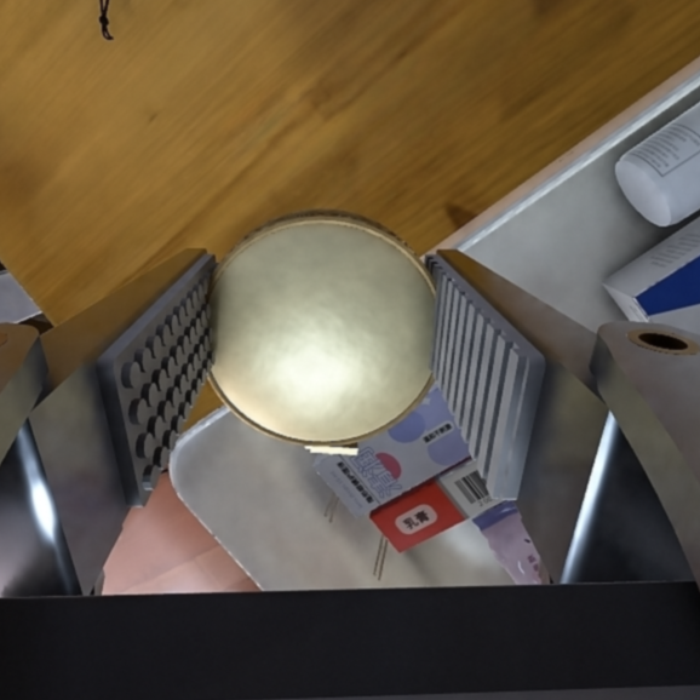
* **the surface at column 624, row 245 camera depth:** 19.9 cm
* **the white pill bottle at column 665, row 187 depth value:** 16.0 cm
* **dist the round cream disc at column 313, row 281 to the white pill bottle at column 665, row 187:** 14.7 cm
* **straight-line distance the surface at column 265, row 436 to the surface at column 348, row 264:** 15.3 cm
